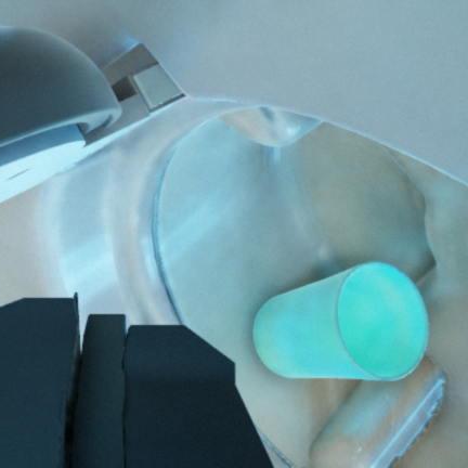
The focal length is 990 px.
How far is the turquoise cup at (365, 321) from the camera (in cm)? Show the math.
Actual size ≈ 7.5 cm
Endpoints: (254, 321), (427, 321)
Apparent size = 427 − 254 = 173 px
Distance = focal length × actual size / apparent size = 990 × 7.5 / 173 = 42.9 cm
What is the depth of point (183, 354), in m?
0.098
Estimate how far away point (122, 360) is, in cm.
9.7
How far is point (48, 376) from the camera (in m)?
0.089
